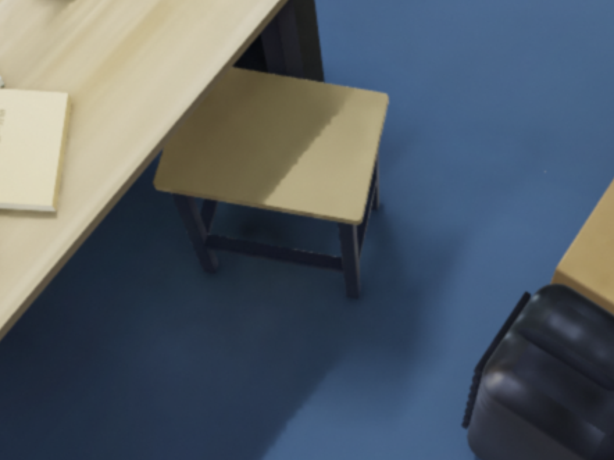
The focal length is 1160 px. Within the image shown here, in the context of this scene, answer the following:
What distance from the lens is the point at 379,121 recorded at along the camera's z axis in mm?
2146

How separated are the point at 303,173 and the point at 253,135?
0.121m

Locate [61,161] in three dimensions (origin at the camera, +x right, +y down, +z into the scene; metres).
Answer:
(-0.374, -0.106, 1.843)

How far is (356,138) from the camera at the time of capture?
7.008 feet

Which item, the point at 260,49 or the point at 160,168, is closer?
the point at 160,168

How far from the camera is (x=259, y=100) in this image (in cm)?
218.0

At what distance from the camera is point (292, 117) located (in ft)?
7.092

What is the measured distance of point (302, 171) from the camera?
2.117m

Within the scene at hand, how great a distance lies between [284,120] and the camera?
2160 millimetres

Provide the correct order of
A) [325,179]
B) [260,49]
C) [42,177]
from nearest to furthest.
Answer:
[42,177]
[325,179]
[260,49]

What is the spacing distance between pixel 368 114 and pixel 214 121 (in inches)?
11.15

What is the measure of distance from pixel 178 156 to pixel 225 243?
1.000 ft

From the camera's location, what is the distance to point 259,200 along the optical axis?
6.890ft

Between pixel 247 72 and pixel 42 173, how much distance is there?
1.715ft

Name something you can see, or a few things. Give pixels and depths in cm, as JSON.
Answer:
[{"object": "stool", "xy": [252, 136], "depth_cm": 215.1}]

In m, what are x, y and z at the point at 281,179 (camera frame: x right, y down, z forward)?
(-0.046, -0.091, 2.113)

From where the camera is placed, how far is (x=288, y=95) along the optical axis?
2.180 metres

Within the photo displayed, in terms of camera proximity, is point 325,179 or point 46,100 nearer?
point 46,100
